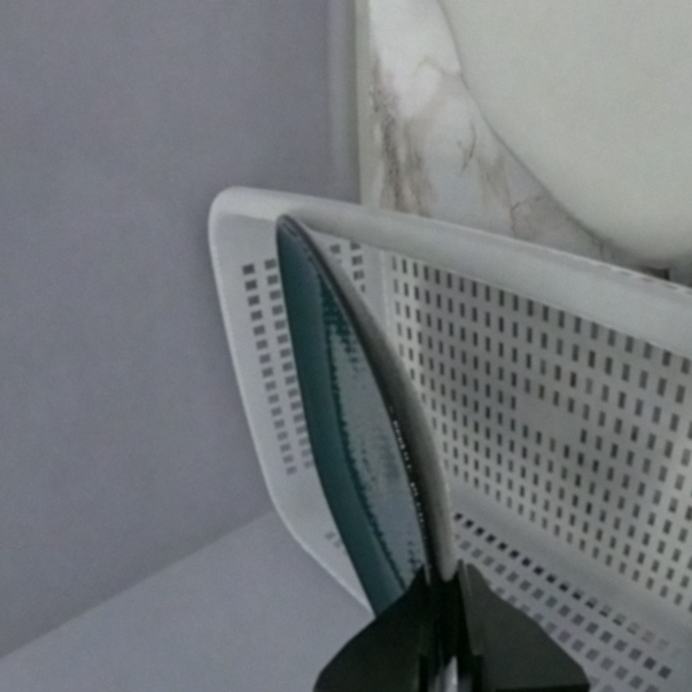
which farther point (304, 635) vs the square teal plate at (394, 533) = point (304, 635)
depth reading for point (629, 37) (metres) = 0.14
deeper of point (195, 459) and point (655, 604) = point (195, 459)
